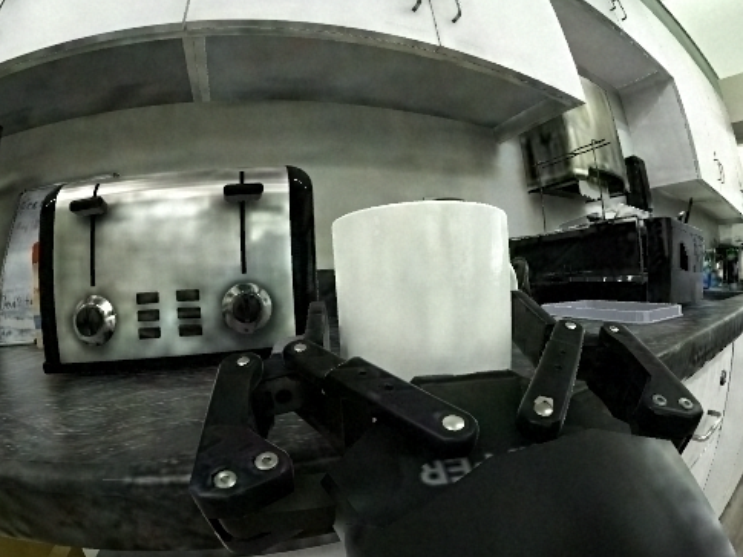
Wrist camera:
forward gripper travel left to the surface at x=75, y=375 = 2.1 in
forward gripper travel left to the surface at x=284, y=299 = 4.9 in
forward gripper travel left to the surface at x=157, y=178 = 5.6 in
the surface at x=157, y=178 L-R distance from jaws = left 7.9 in
